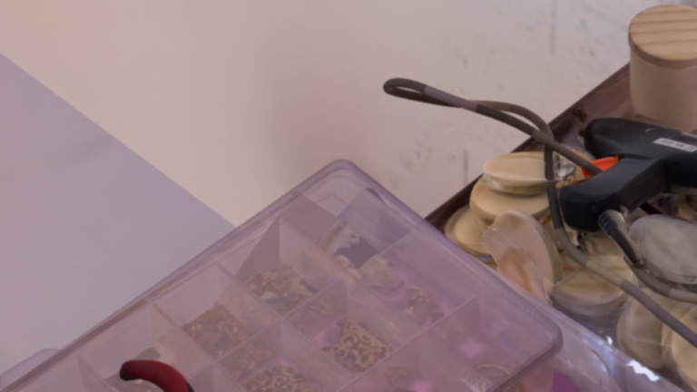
Q: distance between the black hot glue gun at column 604, row 204 and the spot at pixel column 619, row 284? Tell me briefly. 5.4 cm or so.
What's the depth to the black hot glue gun at column 604, row 204? Answer in a sentence. It's roughly 100.8 cm from the lens.
Camera distance of the wooden candle lid at column 670, row 34? Answer in a sentence. The wooden candle lid at column 670, row 34 sits about 110.8 cm away.
Distance of the wooden candle lid at column 670, row 34 relative to the spot at pixel column 528, row 187? Answer in a sentence. They're about 14.3 cm apart.
Depth estimate for the spot at pixel column 619, row 284, please. Answer in a sentence. The spot at pixel column 619, row 284 sits about 97.3 cm away.
From the spot at pixel column 647, row 143, how far is the spot at pixel column 695, row 264? Answer in a sentence. My estimate is 10.6 cm.
